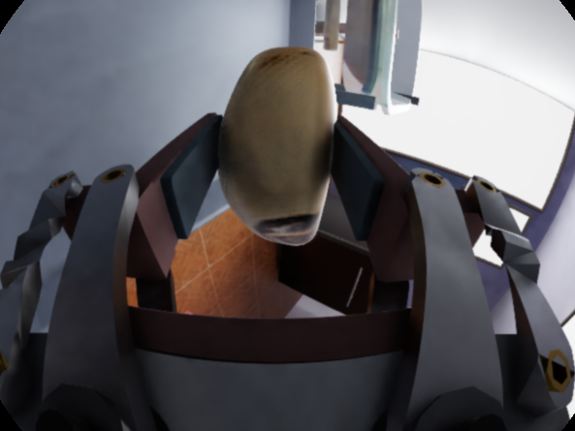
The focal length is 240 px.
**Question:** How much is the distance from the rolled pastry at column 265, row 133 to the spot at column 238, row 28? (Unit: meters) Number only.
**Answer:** 0.15

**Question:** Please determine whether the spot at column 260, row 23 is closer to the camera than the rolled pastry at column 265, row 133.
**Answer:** No

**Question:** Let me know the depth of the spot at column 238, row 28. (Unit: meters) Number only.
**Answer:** 0.15

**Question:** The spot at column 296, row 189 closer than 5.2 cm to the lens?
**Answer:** No

